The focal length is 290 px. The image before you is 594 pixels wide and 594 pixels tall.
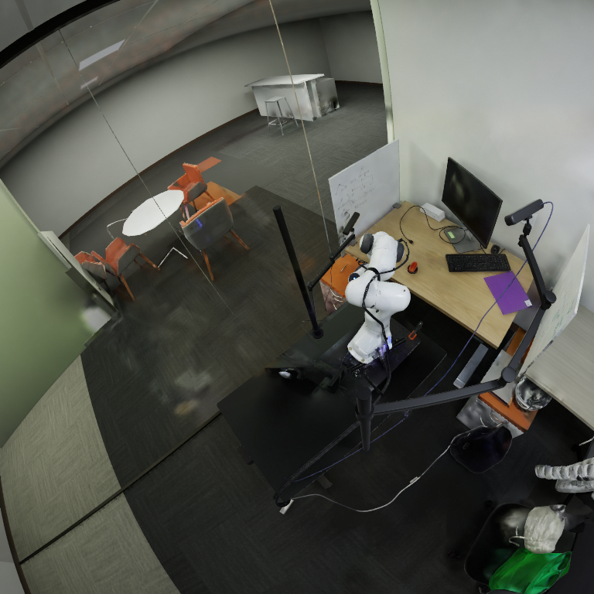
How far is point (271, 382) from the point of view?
1.386m

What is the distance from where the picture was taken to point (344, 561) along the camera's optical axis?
1.340 m

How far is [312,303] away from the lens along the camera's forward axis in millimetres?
1565

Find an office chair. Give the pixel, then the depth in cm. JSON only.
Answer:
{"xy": [493, 552], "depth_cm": 82.2}

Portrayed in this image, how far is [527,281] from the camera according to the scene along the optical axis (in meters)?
1.443

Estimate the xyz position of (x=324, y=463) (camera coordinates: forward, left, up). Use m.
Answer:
(1.094, -0.117, -0.710)

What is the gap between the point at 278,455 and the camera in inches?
45.44

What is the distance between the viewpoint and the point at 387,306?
104.7cm

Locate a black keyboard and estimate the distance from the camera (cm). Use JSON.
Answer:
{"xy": [489, 264], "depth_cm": 156.5}

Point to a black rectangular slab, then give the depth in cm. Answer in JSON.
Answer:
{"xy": [319, 368], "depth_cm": 136.2}

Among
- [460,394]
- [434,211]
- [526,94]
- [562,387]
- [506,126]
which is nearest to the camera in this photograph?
[460,394]

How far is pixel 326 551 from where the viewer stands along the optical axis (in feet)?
4.619

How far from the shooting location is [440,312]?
7.635 feet

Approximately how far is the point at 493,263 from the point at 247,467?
88.17 inches

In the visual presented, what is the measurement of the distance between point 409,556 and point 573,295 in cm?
180.9

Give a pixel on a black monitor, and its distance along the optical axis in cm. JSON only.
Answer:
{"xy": [459, 197], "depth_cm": 157.0}

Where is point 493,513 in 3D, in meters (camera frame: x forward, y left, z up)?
(0.986, -1.051, -1.159)

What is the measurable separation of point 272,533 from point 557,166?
2.897 metres

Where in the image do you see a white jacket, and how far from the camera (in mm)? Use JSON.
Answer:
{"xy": [568, 474], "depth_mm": 760}

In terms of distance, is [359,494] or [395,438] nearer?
[359,494]

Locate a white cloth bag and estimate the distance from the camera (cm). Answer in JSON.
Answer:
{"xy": [538, 517], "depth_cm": 79.8}

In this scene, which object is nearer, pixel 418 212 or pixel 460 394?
pixel 460 394

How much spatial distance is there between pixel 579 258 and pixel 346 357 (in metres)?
1.332
